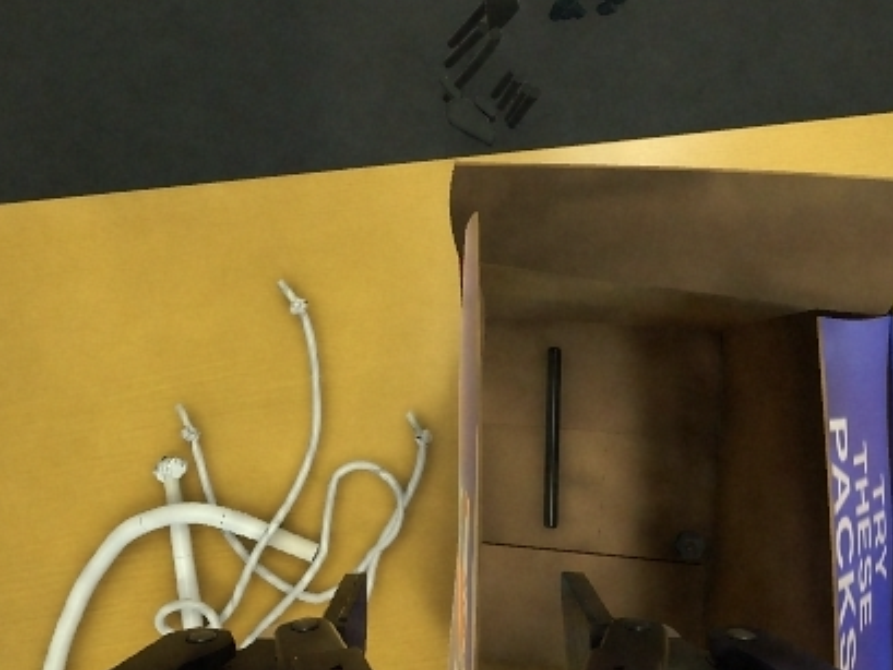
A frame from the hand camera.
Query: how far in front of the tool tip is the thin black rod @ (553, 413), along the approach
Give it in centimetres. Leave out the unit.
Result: 29.2
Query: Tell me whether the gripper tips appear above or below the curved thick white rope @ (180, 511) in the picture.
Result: below
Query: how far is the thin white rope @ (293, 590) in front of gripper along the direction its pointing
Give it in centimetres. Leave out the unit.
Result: 30.0
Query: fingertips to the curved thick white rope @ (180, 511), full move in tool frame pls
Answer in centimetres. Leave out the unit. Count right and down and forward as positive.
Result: -18.5, 3.8, 29.4
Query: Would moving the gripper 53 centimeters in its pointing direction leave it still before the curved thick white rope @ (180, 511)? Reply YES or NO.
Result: NO
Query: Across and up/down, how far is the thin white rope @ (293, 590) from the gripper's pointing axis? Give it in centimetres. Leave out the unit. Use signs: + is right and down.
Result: -10.9, 9.2
